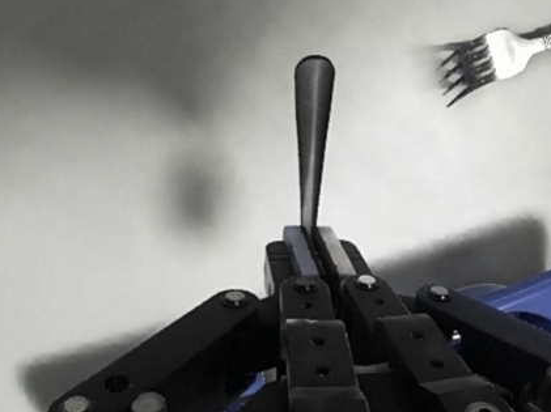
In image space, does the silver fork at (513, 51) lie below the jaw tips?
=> no
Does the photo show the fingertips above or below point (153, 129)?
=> below
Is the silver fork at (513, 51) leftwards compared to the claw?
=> no
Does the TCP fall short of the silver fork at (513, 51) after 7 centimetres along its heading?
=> yes
